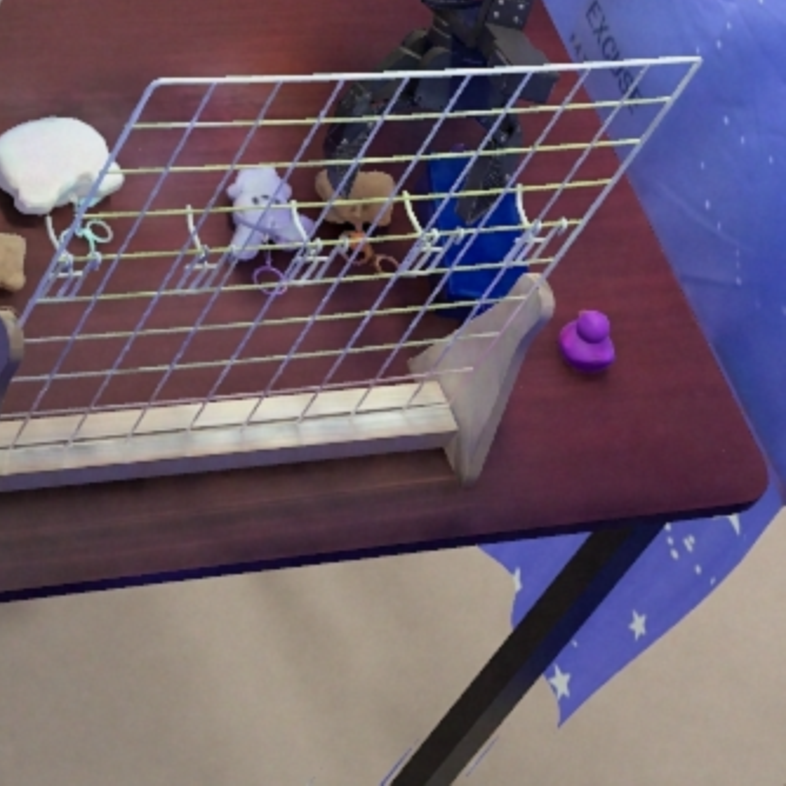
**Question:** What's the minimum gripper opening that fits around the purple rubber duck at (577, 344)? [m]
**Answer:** 0.04 meters

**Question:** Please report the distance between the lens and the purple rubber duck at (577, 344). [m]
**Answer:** 3.23 meters

